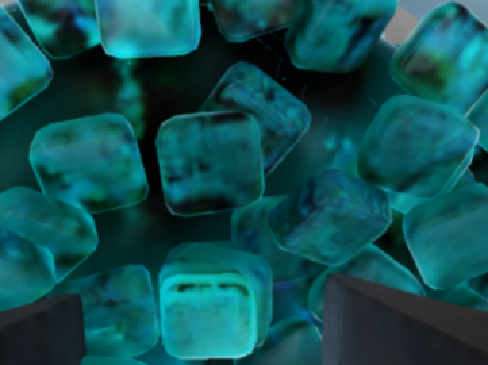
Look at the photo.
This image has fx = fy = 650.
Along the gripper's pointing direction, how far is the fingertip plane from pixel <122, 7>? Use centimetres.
1.9 cm or so.
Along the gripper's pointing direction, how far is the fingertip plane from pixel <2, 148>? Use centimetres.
1.8 cm or so.
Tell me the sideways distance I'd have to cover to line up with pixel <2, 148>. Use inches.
1.3 in left or so.
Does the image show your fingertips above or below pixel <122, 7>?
The fingertips appear below pixel <122, 7> in the image.
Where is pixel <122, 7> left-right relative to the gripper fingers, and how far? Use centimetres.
From here, 1.3 cm left.
